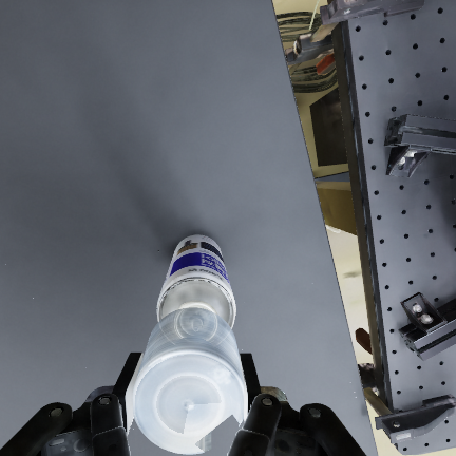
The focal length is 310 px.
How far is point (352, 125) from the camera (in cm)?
36.3
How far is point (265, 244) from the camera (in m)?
0.391
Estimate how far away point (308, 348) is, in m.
0.415
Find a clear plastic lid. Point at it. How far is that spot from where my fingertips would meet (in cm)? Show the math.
Where the fingertips would meet: at (191, 363), depth ≈ 18.2 cm
Clear plastic lid: at (167, 413), depth ≈ 15.4 cm
Forward = object depth - fingertip depth = 15.4 - 18.2 = -2.8 cm
Right of the fingertips ≈ -1.1 cm
Down from the fingertips ≈ 1.3 cm
Distance = sqrt(forward^2 + right^2 + down^2) = sqrt((-2.8)^2 + (-1.1)^2 + 1.3^2) = 3.3 cm
